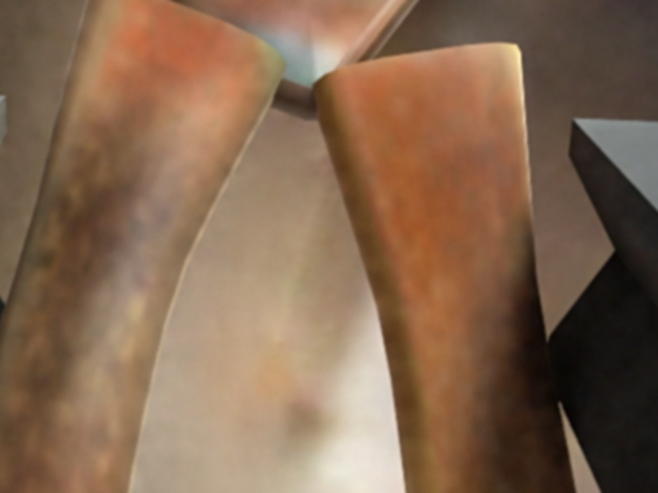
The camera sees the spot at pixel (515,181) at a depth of 103 mm.
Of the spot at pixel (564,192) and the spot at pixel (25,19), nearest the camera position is the spot at pixel (25,19).
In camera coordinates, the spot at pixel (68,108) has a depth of 102 mm.
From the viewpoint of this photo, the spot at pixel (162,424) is 230 mm away.
